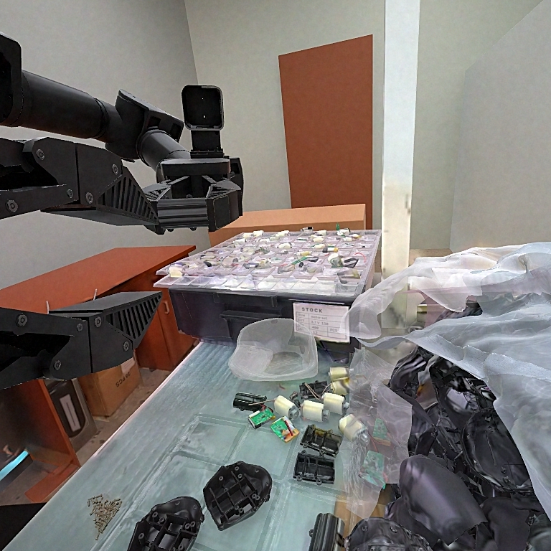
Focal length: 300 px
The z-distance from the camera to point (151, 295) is 183 mm.
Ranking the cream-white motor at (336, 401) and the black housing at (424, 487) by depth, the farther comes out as the cream-white motor.
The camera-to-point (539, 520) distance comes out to 161 mm.
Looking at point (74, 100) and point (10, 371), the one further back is point (74, 100).
